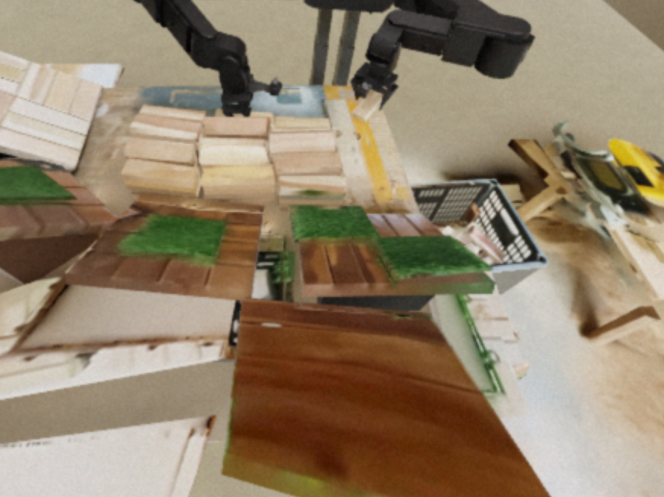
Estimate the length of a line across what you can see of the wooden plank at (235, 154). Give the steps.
Physical size ≈ 14.3 cm
Edges: (200, 153), (266, 156)
Size in pixels = sqrt((266 - 200)^2 + (156 - 153)^2) = 66 px
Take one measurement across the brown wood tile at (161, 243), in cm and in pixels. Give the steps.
Physical size ≈ 26.9 cm
Edges: (98, 238), (257, 253)
Size in pixels = sqrt((257 - 98)^2 + (253 - 238)^2) = 160 px
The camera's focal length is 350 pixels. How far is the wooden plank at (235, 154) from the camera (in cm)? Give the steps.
Depth = focal length * physical size / size in pixels = 350 * 14.3 / 66 = 75.8 cm
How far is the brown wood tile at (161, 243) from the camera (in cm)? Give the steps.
Depth = focal length * physical size / size in pixels = 350 * 26.9 / 160 = 58.8 cm
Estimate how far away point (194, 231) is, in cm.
64.7
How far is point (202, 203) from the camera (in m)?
0.760
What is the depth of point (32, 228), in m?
0.553
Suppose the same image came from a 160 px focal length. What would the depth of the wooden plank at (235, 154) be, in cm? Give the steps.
Depth = focal length * physical size / size in pixels = 160 * 14.3 / 66 = 34.7 cm
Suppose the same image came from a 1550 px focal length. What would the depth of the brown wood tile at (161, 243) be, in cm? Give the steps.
Depth = focal length * physical size / size in pixels = 1550 * 26.9 / 160 = 260.6 cm
